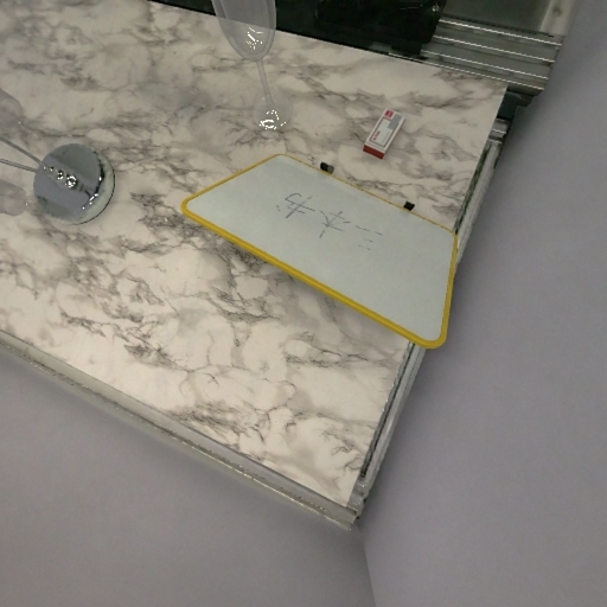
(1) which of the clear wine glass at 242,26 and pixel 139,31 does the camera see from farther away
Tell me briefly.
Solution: pixel 139,31
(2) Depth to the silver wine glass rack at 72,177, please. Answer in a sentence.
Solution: It's about 377 millimeters away.
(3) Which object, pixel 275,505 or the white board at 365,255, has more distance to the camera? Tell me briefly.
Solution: Probably pixel 275,505.
